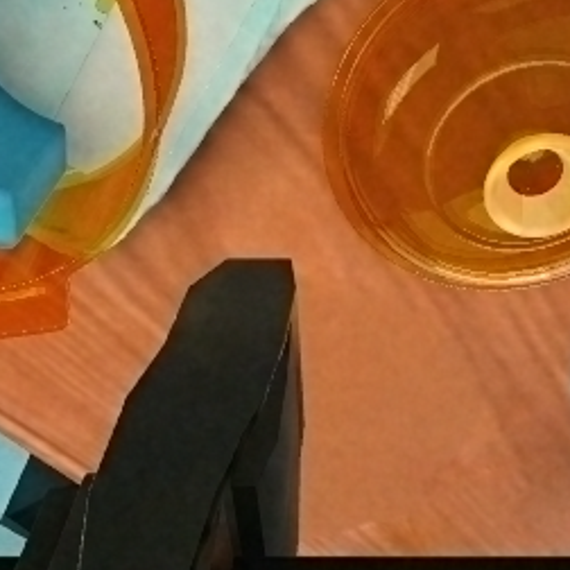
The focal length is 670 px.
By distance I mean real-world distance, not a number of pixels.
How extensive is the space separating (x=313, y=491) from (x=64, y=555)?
7.69 inches

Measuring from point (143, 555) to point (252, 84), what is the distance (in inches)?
4.47

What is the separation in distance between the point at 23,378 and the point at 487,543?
177 mm

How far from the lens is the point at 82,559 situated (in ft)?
0.168

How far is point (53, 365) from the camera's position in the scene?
0.205m

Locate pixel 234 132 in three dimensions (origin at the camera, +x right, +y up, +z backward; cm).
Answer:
(-1.1, 3.5, -15.3)

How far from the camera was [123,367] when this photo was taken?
0.670 feet

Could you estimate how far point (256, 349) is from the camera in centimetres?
7.0

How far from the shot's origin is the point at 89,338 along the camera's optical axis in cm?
19.7

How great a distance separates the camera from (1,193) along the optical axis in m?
0.123

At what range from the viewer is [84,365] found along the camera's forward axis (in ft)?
0.672

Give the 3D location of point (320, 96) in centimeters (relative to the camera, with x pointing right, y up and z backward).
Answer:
(0.8, 4.2, -14.6)

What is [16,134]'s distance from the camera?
0.446 feet

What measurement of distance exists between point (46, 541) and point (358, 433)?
165mm
